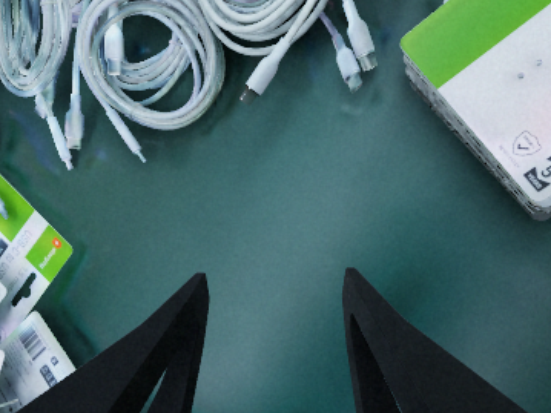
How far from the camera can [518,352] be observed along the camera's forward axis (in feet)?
0.548

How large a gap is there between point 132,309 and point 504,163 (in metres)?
0.232

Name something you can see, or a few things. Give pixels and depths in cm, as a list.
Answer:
- white coil [98, 82]: 20.9 cm

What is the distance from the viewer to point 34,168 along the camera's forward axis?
0.253m

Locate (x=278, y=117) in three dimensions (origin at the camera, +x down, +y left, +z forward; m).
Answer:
(-0.054, -0.002, 0.206)

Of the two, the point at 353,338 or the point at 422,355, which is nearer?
the point at 422,355

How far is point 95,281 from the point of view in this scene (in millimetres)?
235

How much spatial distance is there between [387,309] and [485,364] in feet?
0.437

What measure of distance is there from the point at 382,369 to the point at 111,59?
20.8 cm

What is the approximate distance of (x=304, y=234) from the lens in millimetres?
198

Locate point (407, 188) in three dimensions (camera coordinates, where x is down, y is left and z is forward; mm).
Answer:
(-10, -73, 185)

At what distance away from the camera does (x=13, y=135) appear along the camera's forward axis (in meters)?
0.260

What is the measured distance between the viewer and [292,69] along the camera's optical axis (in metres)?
0.205

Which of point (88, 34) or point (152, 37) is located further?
point (152, 37)

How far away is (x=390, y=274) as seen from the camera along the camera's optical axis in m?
0.185

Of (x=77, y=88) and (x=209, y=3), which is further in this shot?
(x=77, y=88)

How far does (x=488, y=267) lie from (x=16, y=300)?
318 mm

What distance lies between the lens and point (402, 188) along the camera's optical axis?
185 millimetres
